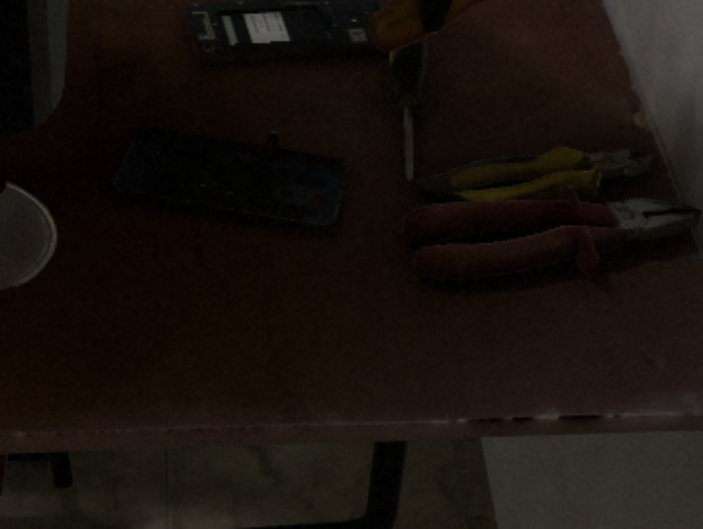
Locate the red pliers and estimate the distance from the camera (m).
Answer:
[590, 226], 1.082 m

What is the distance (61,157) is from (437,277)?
0.26m

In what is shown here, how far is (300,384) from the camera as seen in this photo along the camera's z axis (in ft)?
3.21

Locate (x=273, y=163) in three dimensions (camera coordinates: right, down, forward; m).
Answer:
(-0.050, -0.065, 1.129)

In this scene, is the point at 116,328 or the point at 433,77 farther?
the point at 433,77

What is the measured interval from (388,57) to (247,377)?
0.34 m

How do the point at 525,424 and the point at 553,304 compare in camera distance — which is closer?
the point at 525,424

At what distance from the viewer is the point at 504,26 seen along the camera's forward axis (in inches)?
50.30

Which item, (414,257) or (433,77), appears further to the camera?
(433,77)

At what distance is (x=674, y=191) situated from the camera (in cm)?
114.3

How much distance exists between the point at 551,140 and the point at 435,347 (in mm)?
228

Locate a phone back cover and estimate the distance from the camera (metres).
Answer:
(143, 173), 1.111 metres

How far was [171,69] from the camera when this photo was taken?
120.3 cm

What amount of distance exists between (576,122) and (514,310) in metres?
0.21

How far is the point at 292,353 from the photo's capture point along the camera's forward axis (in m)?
1.00

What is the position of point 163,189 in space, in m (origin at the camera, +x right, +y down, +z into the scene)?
(-0.118, -0.047, 1.100)

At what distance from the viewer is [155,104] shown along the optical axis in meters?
1.17

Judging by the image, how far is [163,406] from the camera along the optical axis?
959 millimetres

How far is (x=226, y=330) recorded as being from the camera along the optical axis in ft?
3.31
